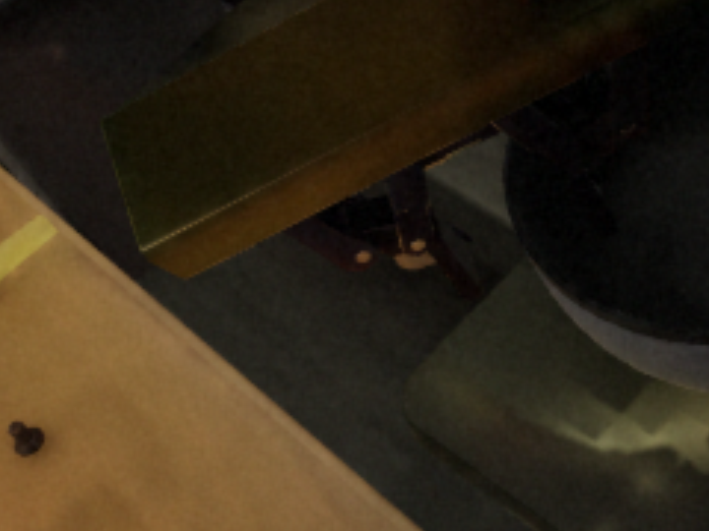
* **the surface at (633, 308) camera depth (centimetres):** 47.0
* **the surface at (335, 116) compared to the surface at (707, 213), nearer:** surface at (335, 116)
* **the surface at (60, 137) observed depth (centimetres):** 146.9
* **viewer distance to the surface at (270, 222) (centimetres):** 25.9
